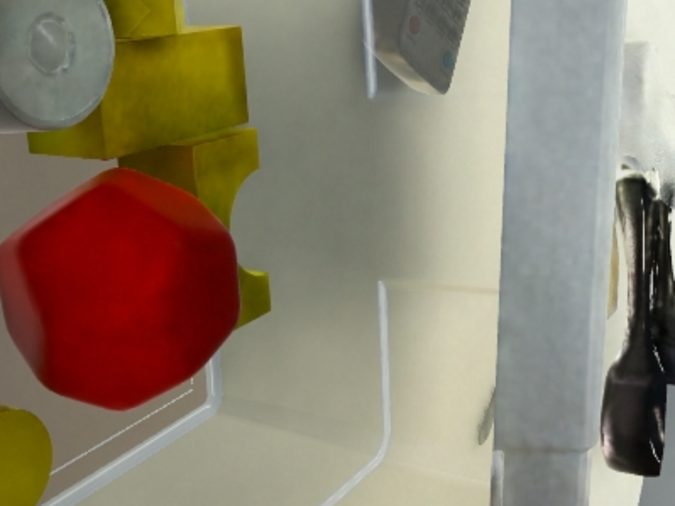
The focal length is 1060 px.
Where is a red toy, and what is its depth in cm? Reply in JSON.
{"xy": [119, 312], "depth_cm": 24.4}
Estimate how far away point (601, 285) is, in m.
0.12
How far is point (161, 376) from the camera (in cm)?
25.8
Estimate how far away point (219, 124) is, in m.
0.30
